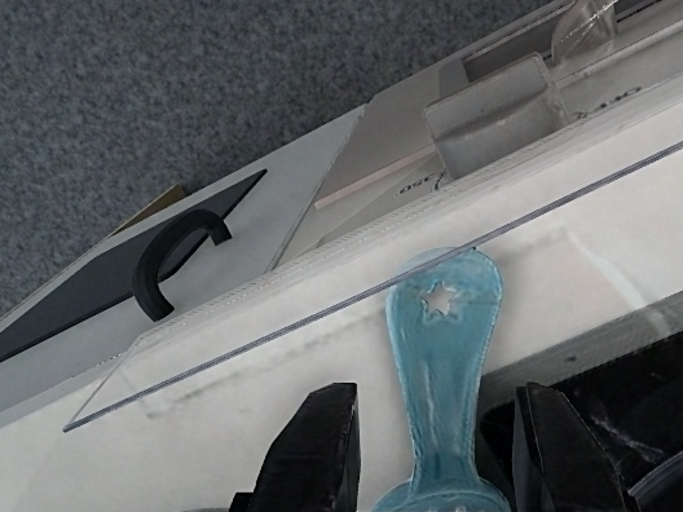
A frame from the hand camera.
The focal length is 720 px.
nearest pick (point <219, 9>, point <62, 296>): point <62, 296>
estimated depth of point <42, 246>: 35.8 inches
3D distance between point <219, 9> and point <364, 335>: 26.6 inches
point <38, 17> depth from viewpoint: 32.2 inches
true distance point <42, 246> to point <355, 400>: 32.6 inches
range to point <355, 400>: 6.3 inches
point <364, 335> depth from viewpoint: 7.3 inches
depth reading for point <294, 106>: 32.0 inches
